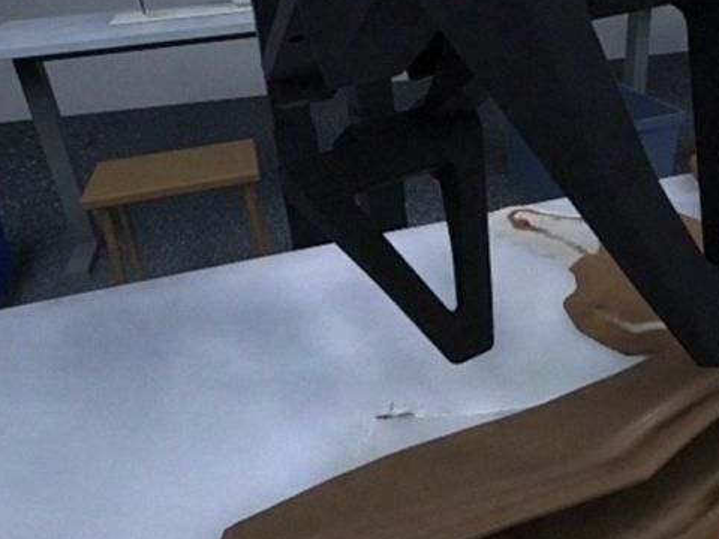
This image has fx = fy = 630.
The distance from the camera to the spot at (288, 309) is 10.4 inches.
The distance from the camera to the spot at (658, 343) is 8.3 inches.
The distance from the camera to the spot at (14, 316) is 11.3 inches.
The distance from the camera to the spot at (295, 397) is 8.7 inches.
